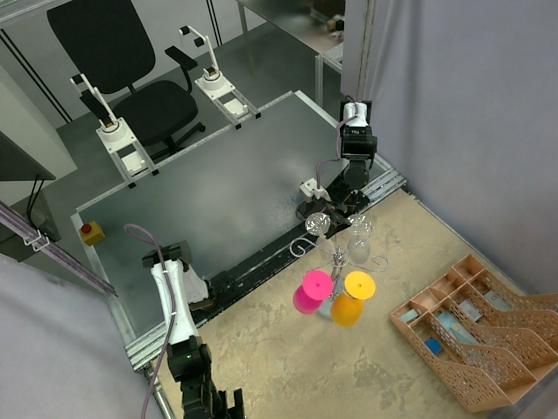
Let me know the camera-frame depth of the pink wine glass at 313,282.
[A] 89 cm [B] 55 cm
A
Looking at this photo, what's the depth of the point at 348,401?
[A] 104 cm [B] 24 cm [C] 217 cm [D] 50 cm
A
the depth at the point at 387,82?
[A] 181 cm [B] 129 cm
B
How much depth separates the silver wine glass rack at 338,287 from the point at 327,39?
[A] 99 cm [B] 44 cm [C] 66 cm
A
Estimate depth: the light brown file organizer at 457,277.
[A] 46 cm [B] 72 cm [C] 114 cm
C
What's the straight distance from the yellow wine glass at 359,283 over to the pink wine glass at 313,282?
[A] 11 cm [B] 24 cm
A
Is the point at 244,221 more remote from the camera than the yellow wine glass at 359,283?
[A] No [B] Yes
B
